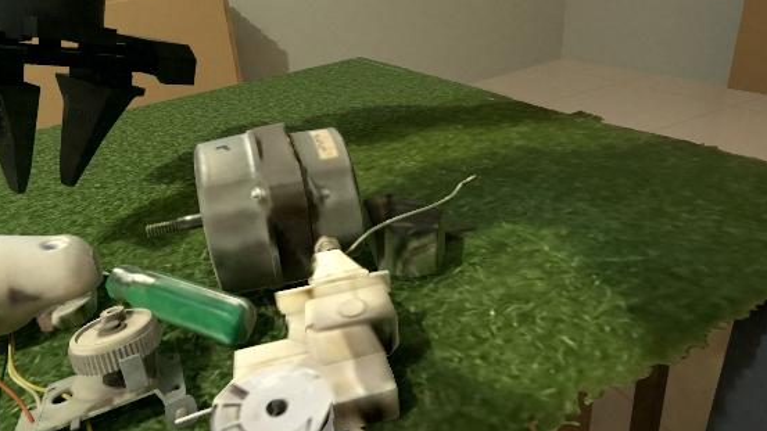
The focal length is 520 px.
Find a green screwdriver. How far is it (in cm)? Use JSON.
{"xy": [138, 287], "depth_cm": 26.8}
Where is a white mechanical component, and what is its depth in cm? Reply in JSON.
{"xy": [352, 373], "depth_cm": 20.4}
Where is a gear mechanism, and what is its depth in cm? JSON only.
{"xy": [104, 381], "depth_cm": 22.4}
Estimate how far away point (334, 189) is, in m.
0.254
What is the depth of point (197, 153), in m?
0.260
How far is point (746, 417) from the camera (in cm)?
28.3
